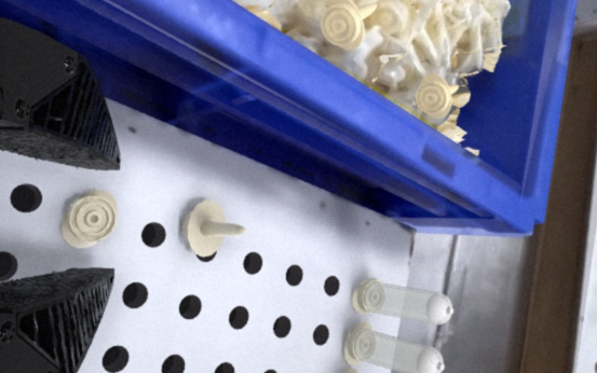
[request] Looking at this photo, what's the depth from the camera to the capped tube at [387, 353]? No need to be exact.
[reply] Around 0.25 m
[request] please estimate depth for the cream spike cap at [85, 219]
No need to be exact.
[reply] Around 0.20 m
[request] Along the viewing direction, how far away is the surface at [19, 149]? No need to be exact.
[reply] Around 0.15 m
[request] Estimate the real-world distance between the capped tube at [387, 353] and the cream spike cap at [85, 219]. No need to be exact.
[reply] Around 0.15 m
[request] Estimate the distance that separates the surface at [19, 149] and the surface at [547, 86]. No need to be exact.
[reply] Around 0.27 m
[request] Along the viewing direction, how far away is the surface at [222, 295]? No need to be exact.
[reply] Around 0.23 m
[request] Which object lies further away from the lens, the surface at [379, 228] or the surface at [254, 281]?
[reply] The surface at [379, 228]
